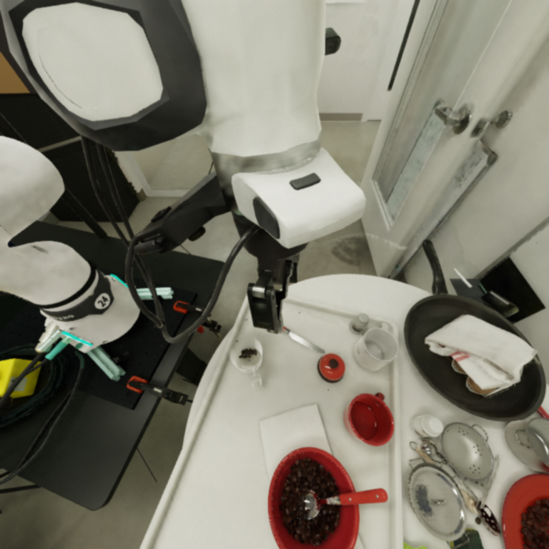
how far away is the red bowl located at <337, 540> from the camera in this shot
40.5cm
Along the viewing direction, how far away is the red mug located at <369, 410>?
54.5cm
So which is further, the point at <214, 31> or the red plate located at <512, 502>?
the red plate located at <512, 502>
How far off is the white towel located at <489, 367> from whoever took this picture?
51.4cm
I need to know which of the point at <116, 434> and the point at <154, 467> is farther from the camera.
the point at <154, 467>
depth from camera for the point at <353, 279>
77.2cm
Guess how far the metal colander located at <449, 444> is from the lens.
50.4cm
